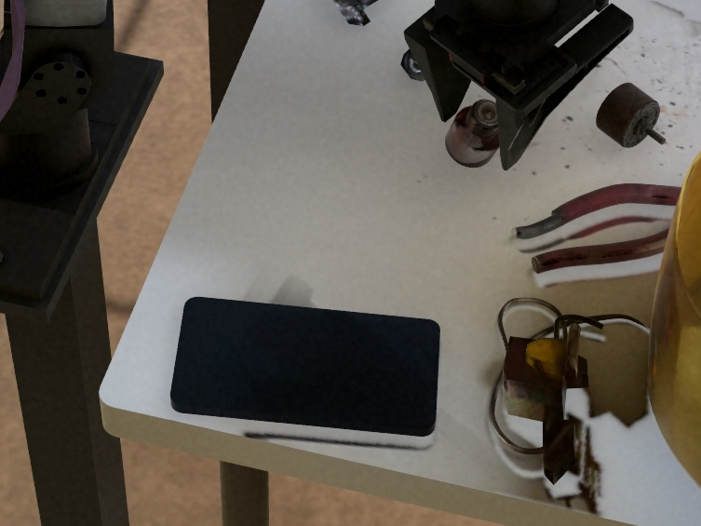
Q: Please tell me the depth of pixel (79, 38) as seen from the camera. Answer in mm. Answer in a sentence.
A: The depth is 1072 mm.
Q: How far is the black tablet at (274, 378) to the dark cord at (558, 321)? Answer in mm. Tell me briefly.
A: Roughly 177 mm in a straight line.
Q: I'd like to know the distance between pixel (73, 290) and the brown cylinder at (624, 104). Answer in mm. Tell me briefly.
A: Somewhere around 384 mm.
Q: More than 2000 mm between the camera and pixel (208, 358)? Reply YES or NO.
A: NO.
